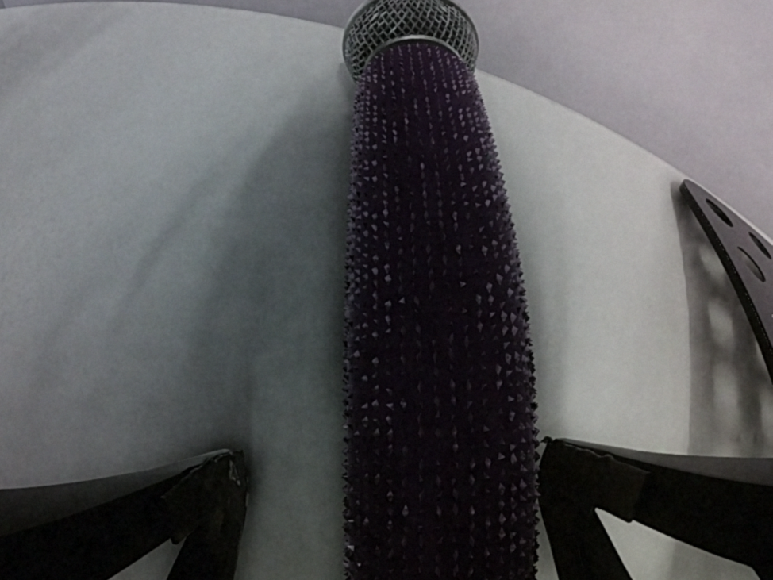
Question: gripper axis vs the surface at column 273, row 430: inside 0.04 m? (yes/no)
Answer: yes

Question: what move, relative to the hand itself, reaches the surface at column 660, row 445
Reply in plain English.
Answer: The move that takes the tool tip to the surface at column 660, row 445, in its own frame, is 0.090 m to the right, 0.015 m down and 0.020 m forward.

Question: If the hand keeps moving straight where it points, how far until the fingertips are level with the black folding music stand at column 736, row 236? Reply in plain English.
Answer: To be level with the black folding music stand, the gripper must still advance 0.070 m.

